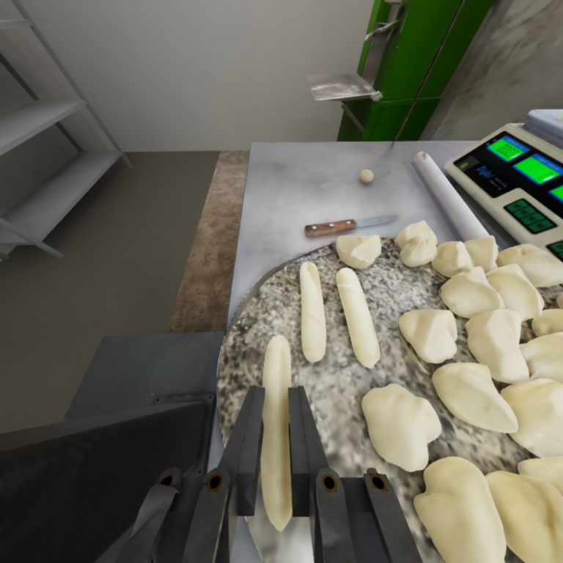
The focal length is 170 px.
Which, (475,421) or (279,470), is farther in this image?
(475,421)

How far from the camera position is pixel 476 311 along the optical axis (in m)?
0.192

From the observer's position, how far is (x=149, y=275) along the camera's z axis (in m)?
1.261

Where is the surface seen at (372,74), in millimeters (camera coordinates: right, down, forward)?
(541, -1227, 1001)

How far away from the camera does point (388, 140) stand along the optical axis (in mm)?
1098

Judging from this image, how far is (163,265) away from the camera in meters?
1.310

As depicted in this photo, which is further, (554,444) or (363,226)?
(363,226)

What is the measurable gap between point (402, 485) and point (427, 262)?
0.239 m

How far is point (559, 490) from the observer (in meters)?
0.122

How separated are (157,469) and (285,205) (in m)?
0.541

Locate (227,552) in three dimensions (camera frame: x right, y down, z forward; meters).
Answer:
(-0.020, 0.102, 0.064)

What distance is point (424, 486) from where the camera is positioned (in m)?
0.134

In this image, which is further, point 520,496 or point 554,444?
point 554,444

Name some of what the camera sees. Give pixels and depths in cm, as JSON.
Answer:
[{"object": "cream dough roll", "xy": [348, 290], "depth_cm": 19.8}, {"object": "white pipe", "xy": [449, 200], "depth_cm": 31.9}, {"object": "knife", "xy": [317, 228], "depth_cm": 29.1}]

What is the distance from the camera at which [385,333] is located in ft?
0.638

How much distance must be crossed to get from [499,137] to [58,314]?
2.099 metres

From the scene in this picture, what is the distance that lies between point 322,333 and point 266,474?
10.8 cm

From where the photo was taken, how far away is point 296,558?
0.116 m
